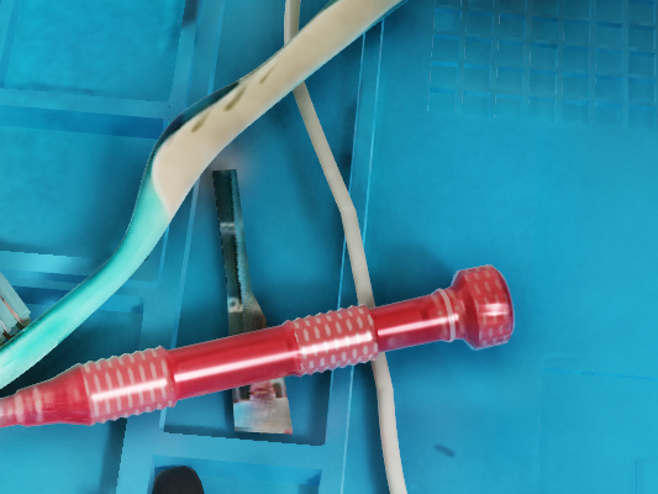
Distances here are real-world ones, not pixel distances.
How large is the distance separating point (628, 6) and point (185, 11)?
0.095 metres

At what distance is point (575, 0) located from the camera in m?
0.476

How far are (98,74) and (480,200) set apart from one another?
8.3 cm

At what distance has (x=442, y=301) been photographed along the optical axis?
40.9 cm

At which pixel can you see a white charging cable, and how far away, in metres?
(338, 183), 0.431 metres

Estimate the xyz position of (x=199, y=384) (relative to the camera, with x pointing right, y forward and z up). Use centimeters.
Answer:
(-2.3, 39.9, -2.5)

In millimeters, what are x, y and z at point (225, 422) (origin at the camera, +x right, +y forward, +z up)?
(-19, 410, -32)

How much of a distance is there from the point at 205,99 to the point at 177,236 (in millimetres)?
27

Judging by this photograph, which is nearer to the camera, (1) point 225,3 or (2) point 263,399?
(2) point 263,399

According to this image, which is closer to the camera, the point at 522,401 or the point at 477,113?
the point at 522,401

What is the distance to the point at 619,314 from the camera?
42.7 centimetres

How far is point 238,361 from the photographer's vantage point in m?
0.400

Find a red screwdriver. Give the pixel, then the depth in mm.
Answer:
[114, 398], 395 mm

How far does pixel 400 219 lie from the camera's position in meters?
0.439

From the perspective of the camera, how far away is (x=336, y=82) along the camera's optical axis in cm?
45.9

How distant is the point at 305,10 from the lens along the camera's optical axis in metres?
0.471

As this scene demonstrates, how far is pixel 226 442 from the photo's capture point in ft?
1.319

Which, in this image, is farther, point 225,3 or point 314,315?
point 225,3

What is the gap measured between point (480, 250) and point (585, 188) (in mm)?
27

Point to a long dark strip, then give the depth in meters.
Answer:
[236,266], 0.427 meters
